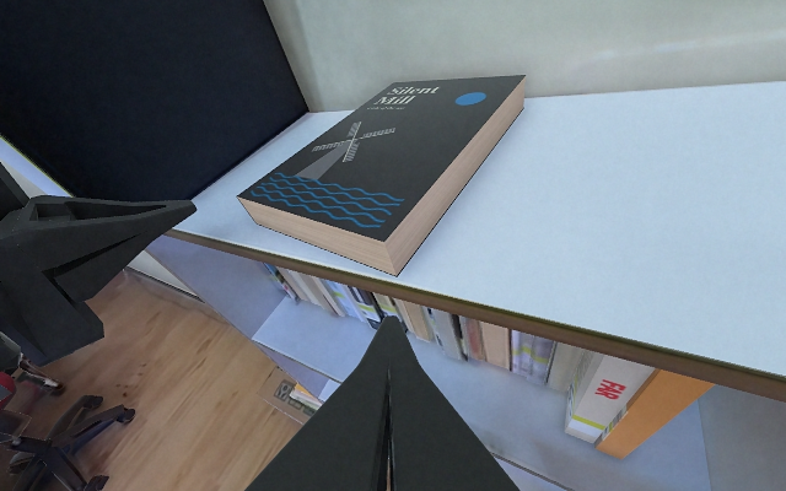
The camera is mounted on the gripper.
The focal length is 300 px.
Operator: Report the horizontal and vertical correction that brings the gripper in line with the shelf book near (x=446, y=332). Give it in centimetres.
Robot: right 6.4 and down 19.2
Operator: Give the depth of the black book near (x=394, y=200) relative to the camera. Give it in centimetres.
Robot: 16.3
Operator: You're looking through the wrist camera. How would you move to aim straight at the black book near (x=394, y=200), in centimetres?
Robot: right 0.1 and up 2.2
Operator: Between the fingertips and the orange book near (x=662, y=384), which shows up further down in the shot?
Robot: the orange book near (x=662, y=384)
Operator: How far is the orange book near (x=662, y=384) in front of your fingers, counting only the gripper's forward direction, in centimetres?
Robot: 4.5
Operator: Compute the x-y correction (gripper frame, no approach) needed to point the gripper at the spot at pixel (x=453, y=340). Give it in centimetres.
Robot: right 7.4 and down 20.7
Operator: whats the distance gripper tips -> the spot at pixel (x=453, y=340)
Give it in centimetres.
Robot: 29.0
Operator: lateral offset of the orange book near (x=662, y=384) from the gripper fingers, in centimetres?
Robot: right 17.3
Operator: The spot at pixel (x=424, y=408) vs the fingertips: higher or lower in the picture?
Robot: lower
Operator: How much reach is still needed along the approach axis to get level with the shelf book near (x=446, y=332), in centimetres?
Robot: 18.8
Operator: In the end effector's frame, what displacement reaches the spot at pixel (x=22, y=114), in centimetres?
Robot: left 24.6, up 5.9 and forward 13.0
